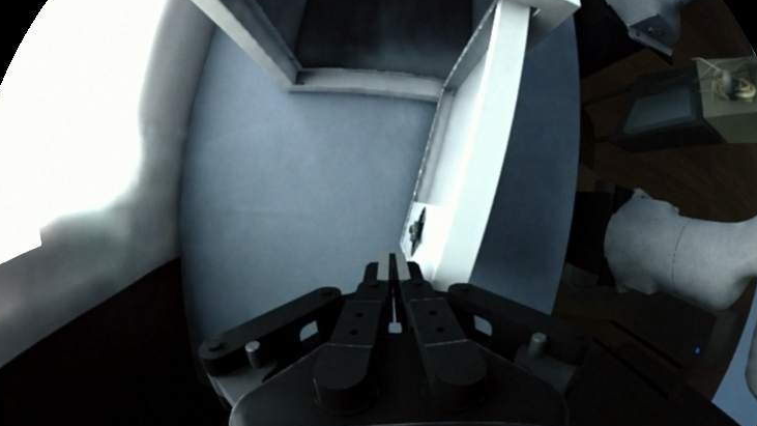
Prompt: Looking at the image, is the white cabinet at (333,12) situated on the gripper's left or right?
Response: Left!

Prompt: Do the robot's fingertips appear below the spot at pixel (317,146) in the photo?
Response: Yes.

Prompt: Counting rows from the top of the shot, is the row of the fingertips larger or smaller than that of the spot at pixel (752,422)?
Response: The row number is smaller for the fingertips.

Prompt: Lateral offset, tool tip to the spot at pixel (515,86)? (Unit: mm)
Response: My estimate is 65mm right.

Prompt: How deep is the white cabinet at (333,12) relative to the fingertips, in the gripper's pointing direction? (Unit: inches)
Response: About 10.2in, forward only.

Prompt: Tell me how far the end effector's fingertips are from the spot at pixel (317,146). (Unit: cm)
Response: I estimate 26.2cm.

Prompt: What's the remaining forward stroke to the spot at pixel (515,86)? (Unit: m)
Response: About 0.006m along the axis.

